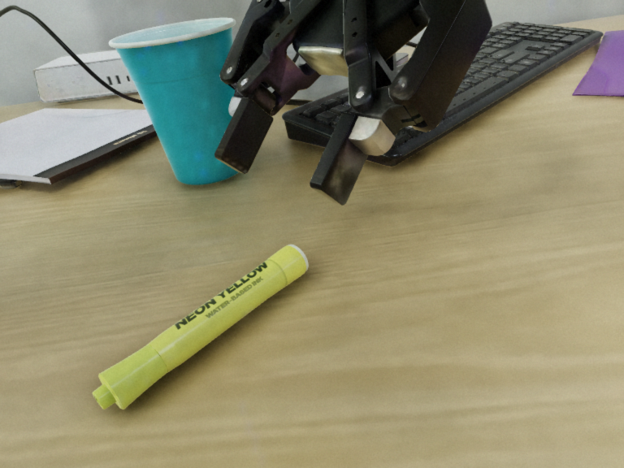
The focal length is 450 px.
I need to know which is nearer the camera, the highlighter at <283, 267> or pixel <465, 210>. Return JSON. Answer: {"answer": "highlighter at <283, 267>"}
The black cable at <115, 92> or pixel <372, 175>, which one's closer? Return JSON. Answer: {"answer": "pixel <372, 175>"}
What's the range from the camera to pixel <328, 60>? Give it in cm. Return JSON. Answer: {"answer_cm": 22.6}
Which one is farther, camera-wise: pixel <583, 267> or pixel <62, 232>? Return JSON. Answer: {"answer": "pixel <62, 232>"}
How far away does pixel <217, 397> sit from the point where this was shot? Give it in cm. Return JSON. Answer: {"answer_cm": 19.2}
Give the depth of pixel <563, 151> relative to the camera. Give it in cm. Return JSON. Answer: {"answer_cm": 34.3}
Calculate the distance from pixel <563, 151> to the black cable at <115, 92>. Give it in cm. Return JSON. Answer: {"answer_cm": 50.5}
